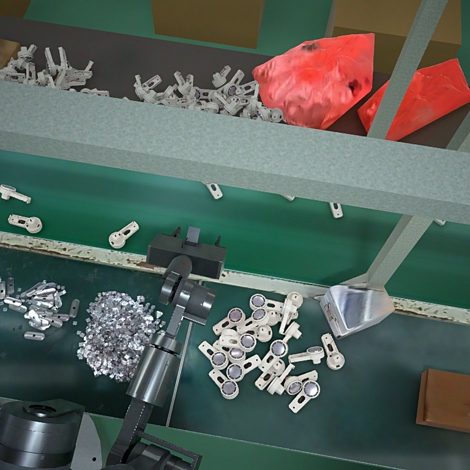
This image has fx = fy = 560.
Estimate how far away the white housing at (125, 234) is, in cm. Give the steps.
Actual span ≈ 9.2 cm
Opposite edges: (110, 244), (138, 227)
Apparent span = √((138 − 110)² + (244 − 227)²) = 33 px
Depth = focal length × actual span / apparent span = 560 × 9.2 / 33 = 156.1 cm
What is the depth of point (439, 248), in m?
1.619
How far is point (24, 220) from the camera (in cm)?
159.8
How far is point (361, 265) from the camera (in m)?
1.587
